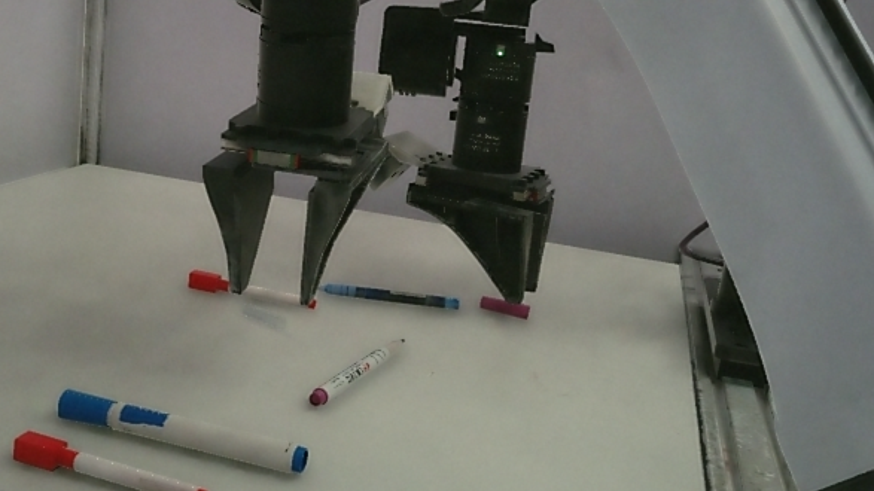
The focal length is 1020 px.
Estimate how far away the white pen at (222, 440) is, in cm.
57.5
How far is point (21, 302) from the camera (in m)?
0.75
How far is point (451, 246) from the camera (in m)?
1.05
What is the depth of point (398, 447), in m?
0.59
